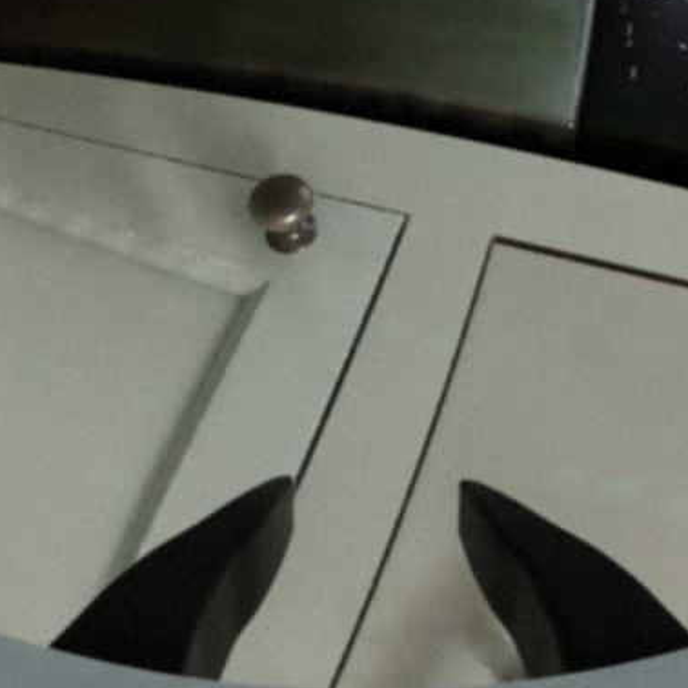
Give me the range from the camera to point [390, 457]. Answer in inches. Reply in plain English. In camera coordinates, point [390, 457] has a depth of 9.1 inches.
Could you check which is nearer to the camera, point [410, 168] or point [108, 59]? Reply in plain English. Out of point [410, 168] and point [108, 59], closest to the camera is point [410, 168].
what depth is point [57, 364] at
Answer in inches. Reply in plain English. Seen from the camera, point [57, 364] lies at a depth of 11.1 inches.
Guess how far point [588, 570] is from the lens. Answer in inches. Reply in plain English. From the viewpoint of this photo, point [588, 570] is 3.8 inches away.
What distance is point [677, 446] from the camera at? Answer in inches. Reply in plain English. The estimated depth of point [677, 446] from the camera is 8.4 inches.
What distance separates point [677, 446] from point [588, 570]? Answer in inches. Reply in plain English. The actual distance between point [677, 446] and point [588, 570] is close to 5.9 inches.
Estimate how far from the lens point [383, 388] is. Answer in inches. Reply in plain English. The z-distance from the camera to point [383, 388] is 9.6 inches.
